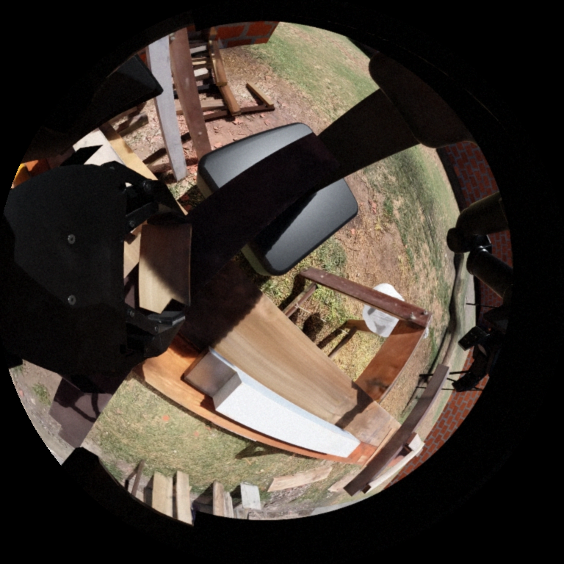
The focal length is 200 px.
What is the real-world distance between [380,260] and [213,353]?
144.3 cm

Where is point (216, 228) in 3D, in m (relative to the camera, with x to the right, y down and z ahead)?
(-0.065, -0.052, 0.183)

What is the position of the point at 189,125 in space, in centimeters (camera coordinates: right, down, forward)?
(-37.8, -63.7, 56.4)

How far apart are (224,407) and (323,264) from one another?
1.016 m

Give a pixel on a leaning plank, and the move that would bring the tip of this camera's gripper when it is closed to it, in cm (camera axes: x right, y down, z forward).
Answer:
(219, 490), offset (-37.8, 156.4, 67.7)

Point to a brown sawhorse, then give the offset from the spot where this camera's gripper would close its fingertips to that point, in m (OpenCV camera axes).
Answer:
[403,331], offset (0.542, 0.196, 0.473)

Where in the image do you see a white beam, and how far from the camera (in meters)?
[250, 396], 0.225 meters

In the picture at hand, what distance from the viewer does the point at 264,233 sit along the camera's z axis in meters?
0.713

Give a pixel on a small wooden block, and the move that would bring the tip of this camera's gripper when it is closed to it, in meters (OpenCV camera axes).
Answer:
[167, 283], offset (0.003, 0.013, -0.019)

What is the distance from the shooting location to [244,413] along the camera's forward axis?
0.223m

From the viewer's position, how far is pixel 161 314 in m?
0.134

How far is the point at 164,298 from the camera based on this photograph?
0.133 meters

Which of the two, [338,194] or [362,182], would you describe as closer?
[338,194]

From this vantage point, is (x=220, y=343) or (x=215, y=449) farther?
(x=215, y=449)

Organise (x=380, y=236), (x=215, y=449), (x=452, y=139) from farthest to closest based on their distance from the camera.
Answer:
1. (x=380, y=236)
2. (x=215, y=449)
3. (x=452, y=139)

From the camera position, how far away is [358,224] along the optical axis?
1263mm

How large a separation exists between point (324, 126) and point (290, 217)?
38.62 inches

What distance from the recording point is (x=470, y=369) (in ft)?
0.844

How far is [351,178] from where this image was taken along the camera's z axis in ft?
3.989

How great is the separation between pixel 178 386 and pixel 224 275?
0.179m

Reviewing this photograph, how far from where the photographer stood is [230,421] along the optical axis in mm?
269
